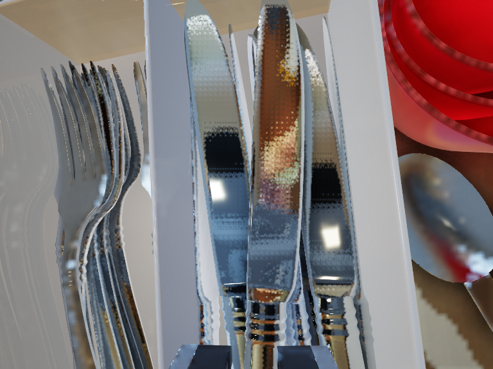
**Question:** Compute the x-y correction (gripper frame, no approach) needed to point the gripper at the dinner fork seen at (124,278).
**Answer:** It's 6.1 cm to the left and 1.5 cm up.

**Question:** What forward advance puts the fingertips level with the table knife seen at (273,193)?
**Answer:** 1.3 cm more.

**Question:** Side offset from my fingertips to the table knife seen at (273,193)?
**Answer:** Approximately 0.7 cm to the right.

